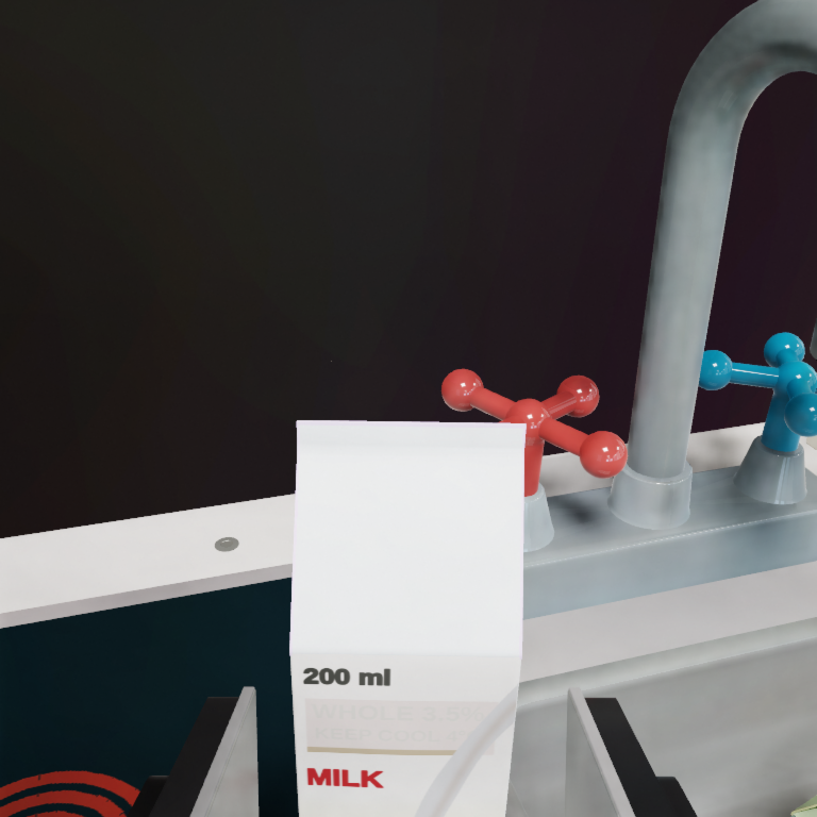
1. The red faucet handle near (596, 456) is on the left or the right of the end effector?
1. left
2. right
2
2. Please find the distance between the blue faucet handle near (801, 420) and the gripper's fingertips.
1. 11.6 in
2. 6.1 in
2
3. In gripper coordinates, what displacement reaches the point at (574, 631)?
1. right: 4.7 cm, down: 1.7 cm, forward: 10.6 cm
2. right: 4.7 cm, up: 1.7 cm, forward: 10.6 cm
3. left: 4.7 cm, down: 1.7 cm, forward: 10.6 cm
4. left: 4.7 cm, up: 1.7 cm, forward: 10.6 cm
1
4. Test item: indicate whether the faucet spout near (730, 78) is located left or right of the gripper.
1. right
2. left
1
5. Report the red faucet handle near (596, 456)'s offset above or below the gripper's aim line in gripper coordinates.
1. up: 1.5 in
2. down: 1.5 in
1
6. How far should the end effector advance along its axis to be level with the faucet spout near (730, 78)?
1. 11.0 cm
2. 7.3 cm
2
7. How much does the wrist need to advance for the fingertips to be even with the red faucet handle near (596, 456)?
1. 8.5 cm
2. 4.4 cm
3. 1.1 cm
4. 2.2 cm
1
